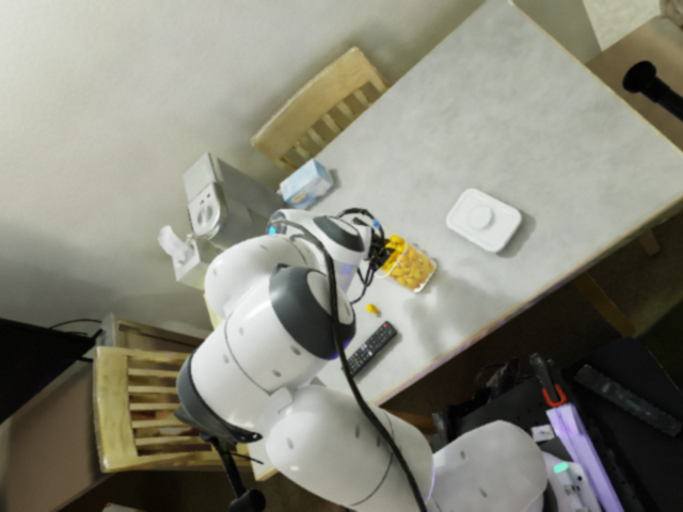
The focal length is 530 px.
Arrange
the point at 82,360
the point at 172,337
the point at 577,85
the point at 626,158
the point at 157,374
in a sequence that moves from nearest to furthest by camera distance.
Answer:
the point at 626,158, the point at 577,85, the point at 157,374, the point at 82,360, the point at 172,337

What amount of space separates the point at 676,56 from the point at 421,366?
1.038 metres

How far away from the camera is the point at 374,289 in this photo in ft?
4.361

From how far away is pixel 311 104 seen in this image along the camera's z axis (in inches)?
61.32

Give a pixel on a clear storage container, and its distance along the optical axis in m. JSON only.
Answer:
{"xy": [423, 266], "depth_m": 1.193}

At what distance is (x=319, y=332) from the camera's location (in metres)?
0.513

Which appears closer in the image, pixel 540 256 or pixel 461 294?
pixel 540 256

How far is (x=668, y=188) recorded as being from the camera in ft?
3.279

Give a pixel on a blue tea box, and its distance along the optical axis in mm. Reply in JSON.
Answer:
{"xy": [300, 181], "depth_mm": 1501}

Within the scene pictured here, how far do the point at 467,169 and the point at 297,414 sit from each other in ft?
2.985

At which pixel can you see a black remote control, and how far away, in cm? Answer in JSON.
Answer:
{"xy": [354, 364], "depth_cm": 126.4}

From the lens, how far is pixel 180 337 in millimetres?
2357

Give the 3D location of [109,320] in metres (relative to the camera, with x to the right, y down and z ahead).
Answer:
(-0.919, 0.256, 2.099)

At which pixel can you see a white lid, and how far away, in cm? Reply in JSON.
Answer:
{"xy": [489, 221], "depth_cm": 115.4}

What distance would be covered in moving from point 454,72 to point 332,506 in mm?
1631

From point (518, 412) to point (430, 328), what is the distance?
0.262 m

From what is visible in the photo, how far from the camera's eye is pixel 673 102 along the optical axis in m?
0.658

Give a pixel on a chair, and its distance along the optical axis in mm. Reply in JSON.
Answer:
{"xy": [117, 404], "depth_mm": 1687}

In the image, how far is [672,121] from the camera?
52.30 inches

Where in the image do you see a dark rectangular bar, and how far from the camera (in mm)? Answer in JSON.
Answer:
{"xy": [620, 397], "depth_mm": 953}

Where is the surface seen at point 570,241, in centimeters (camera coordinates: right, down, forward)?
(46.1, -2.9, 107.7)

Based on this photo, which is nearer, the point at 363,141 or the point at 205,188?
the point at 205,188

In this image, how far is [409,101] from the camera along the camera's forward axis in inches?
57.42
